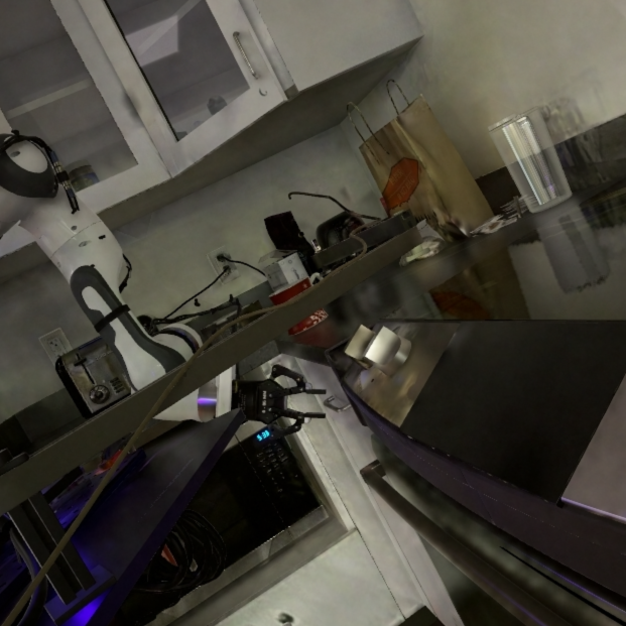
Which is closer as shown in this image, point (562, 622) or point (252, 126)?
point (562, 622)

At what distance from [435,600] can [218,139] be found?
116.0cm

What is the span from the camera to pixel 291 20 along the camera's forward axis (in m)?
1.30

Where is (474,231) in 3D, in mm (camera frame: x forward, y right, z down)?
(1279, 352, -178)

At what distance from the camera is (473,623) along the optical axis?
31.43 inches

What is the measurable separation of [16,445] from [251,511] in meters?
0.71

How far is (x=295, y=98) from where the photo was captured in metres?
1.36

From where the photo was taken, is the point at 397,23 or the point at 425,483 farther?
the point at 397,23

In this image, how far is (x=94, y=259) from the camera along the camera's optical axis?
0.97m

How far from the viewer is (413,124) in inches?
51.68

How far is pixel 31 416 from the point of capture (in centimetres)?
175.2

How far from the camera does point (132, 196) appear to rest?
1.50m

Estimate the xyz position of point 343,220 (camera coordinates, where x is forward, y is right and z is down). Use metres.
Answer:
(1.751, 0.091, -0.277)

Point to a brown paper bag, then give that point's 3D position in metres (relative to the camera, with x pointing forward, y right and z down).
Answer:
(433, 168), at (1.286, 0.266, -0.317)

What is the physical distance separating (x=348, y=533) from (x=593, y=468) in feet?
3.65

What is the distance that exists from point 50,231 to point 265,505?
0.82 metres

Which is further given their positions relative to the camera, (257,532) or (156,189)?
(156,189)

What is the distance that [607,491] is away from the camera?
1.080ft

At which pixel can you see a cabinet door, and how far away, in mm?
[166, 60], 1421 mm
